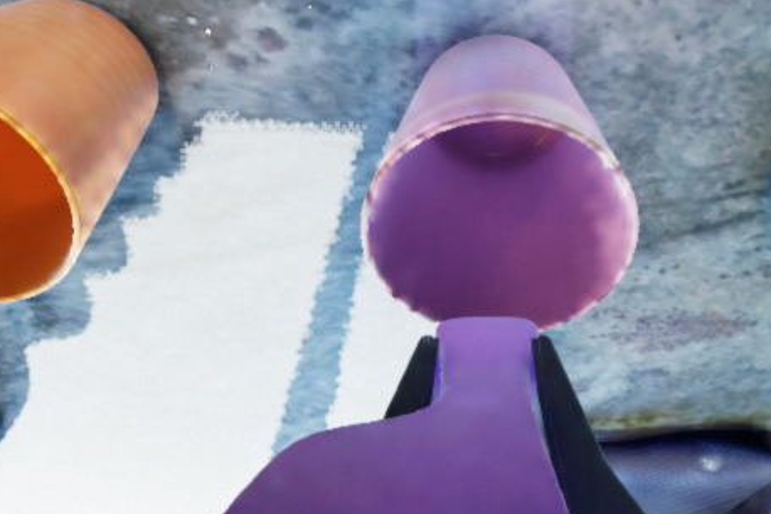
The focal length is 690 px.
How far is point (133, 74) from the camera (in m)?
0.228
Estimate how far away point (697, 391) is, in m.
0.350
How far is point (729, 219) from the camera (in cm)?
29.1
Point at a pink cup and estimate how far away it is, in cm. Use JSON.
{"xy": [487, 147], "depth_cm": 26.9}
